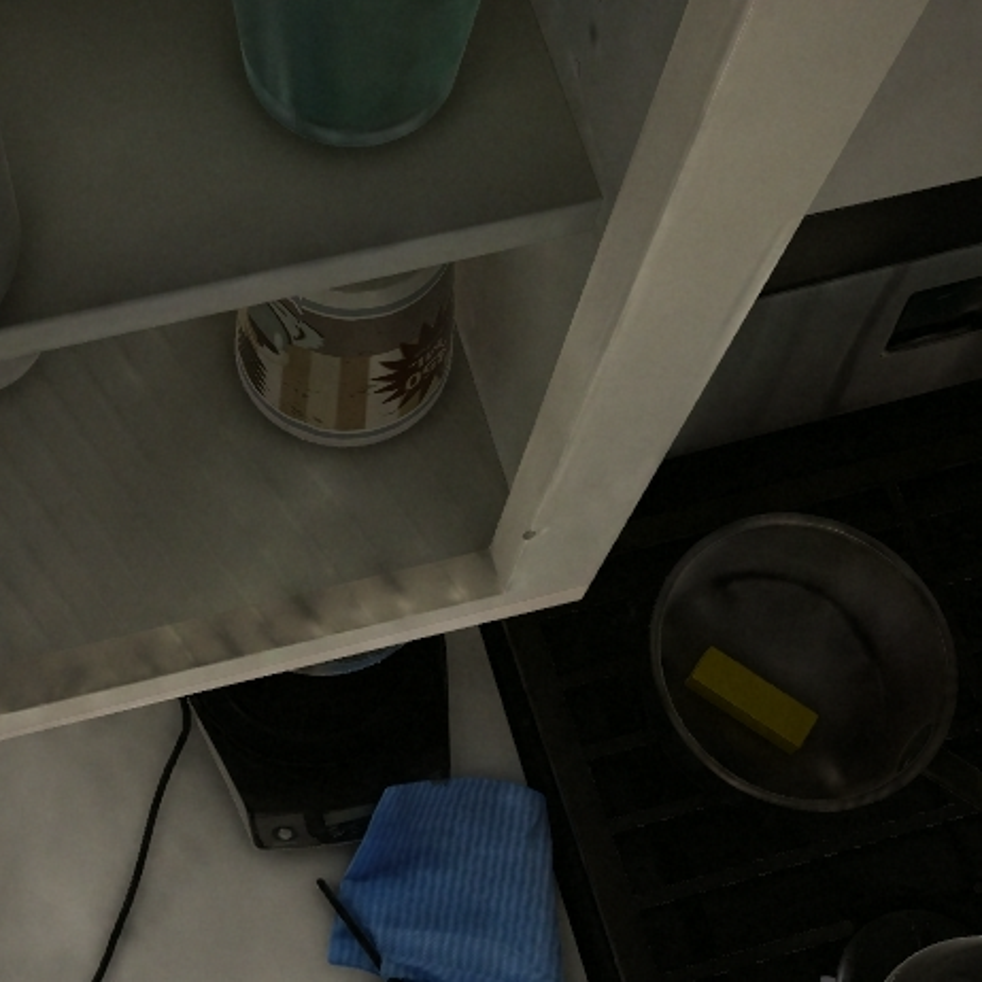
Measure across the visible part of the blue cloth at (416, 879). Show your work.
Real size ≈ 14.0 cm
Opposite edges: (342, 879), (552, 879)
Apparent size = 552 - 342 = 210 px
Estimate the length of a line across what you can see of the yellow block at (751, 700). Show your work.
Real size ≈ 8.2 cm
Opposite edges: (697, 665), (805, 735)
Apparent size = √((805 - 697)² + (735 - 665)²) = 129 px
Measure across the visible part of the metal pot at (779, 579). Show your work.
Real size ≈ 19.9 cm
Opposite edges: (641, 669), (956, 658)
Apparent size = √((956 - 641)² + (669 - 658)²) = 315 px
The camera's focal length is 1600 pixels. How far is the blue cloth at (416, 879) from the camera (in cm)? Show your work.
Depth = focal length · real size / apparent size = 1600 · 14.0 / 210 = 106.7 cm
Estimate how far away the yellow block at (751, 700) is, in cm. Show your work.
Depth = focal length · real size / apparent size = 1600 · 8.2 / 129 = 101.7 cm
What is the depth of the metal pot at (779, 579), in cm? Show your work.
Depth = focal length · real size / apparent size = 1600 · 19.9 / 315 = 101.1 cm
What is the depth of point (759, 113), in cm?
32.6
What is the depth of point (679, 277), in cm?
39.0
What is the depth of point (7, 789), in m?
1.10
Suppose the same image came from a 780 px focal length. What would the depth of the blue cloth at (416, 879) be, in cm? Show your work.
Depth = focal length · real size / apparent size = 780 · 14.0 / 210 = 52.0 cm
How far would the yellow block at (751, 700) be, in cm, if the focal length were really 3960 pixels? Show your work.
Depth = focal length · real size / apparent size = 3960 · 8.2 / 129 = 251.7 cm
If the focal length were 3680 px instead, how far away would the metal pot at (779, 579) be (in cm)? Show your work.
Depth = focal length · real size / apparent size = 3680 · 19.9 / 315 = 232.5 cm
